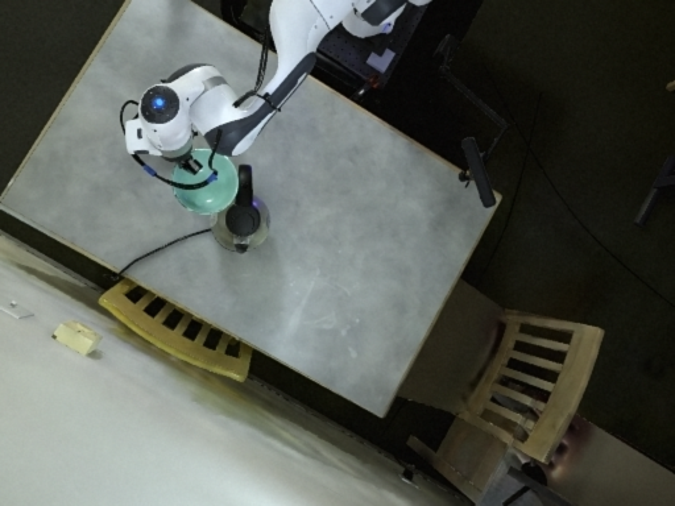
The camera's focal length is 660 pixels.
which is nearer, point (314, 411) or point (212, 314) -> Point (212, 314), I think.
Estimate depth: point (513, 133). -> 2.8 meters.
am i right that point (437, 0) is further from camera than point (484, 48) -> no
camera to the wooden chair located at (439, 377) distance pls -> 2.2 meters.
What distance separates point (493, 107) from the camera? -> Approximately 2.8 meters.
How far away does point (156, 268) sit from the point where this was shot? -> Looks like 1.8 meters.
